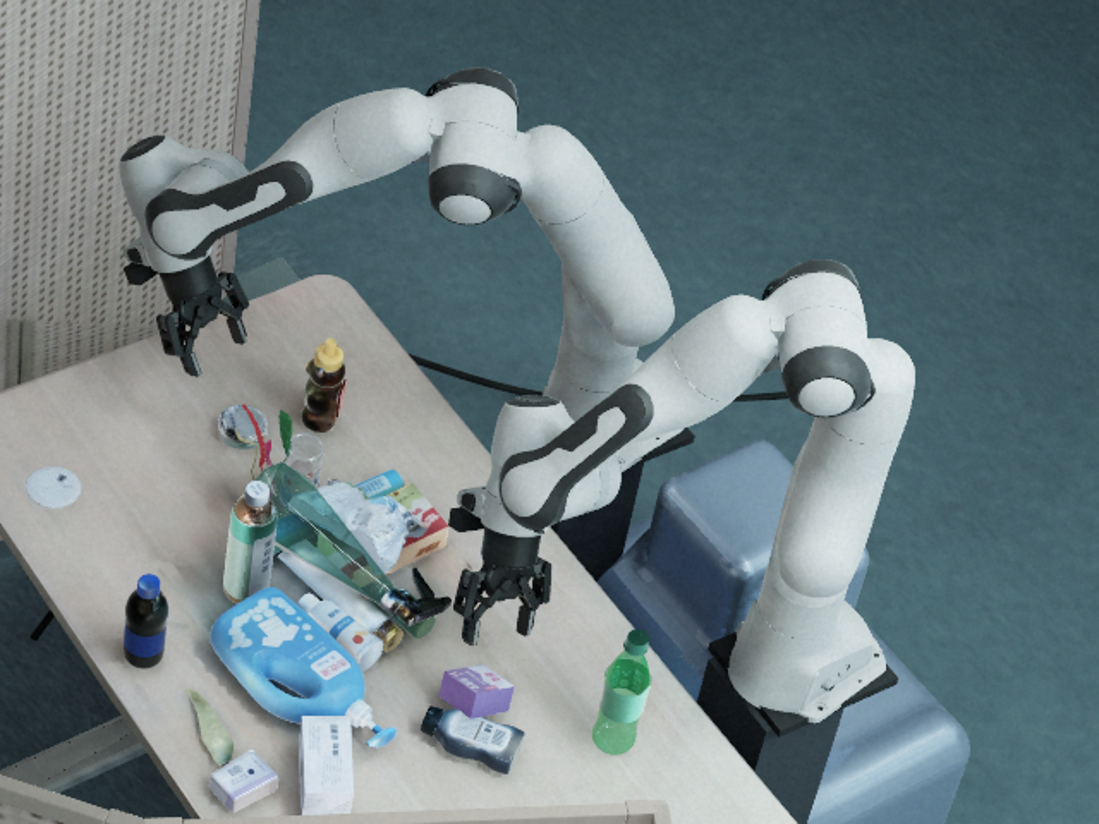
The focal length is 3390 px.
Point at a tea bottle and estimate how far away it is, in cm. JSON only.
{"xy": [237, 587], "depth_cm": 457.7}
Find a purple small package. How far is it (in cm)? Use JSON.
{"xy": [493, 696], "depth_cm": 448.8}
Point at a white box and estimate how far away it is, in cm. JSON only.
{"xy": [325, 745], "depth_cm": 439.4}
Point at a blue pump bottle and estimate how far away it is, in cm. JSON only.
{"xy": [253, 639], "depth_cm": 449.3}
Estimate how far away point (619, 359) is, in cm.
473.1
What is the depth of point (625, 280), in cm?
456.5
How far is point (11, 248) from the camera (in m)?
4.968
